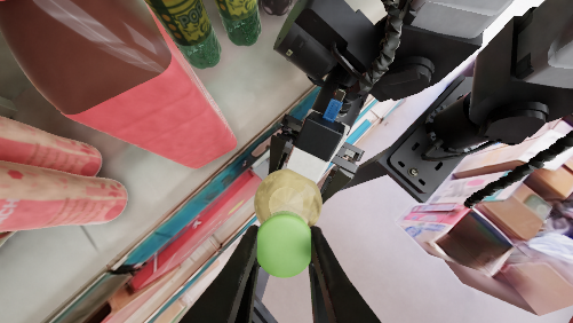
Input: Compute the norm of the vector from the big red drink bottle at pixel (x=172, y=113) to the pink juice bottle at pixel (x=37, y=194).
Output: The segment joining the big red drink bottle at pixel (x=172, y=113) and the pink juice bottle at pixel (x=37, y=194) has a length of 15.6 centimetres.
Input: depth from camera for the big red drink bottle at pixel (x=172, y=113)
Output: The big red drink bottle at pixel (x=172, y=113) is at a depth of 16.9 centimetres.
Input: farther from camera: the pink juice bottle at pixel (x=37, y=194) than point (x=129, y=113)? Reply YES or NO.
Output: YES
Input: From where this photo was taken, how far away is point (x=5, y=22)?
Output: Point (x=5, y=22) appears at a camera distance of 9.6 centimetres.
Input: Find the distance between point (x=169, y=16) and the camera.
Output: The distance between the lens and point (x=169, y=16) is 24.4 centimetres.
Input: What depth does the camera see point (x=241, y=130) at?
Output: The estimated depth of point (x=241, y=130) from the camera is 31.7 centimetres.
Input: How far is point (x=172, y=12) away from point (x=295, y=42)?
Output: Measured point to point, point (x=172, y=12) and point (x=295, y=42) are 17.4 centimetres apart.
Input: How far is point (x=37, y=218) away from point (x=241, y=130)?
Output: The straight-line distance between point (x=37, y=218) and point (x=241, y=130) is 24.0 centimetres.
